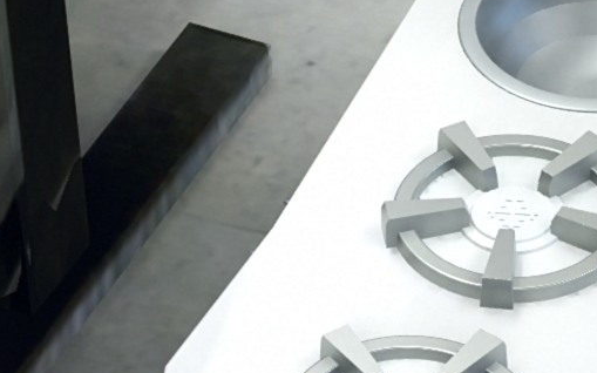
**Question:** Pick the farther one: point (337, 223) or point (238, 41).
[a] point (337, 223) [b] point (238, 41)
**Answer:** b

**Question:** Looking at this photo, what's the depth of point (106, 280)?
[a] 2.7 metres [b] 1.2 metres
**Answer:** a

**Question:** Please compare point (534, 171) and point (24, 313) and say which is nearer to the camera.
[a] point (24, 313) [b] point (534, 171)
**Answer:** b

**Question:** Tell me the distance from the viewpoint to point (291, 183).
[a] 2.8 metres [b] 4.9 metres
**Answer:** a

**Question:** what is distance of point (21, 364) to the camera
[a] 5.4 metres [b] 2.6 metres
**Answer:** b

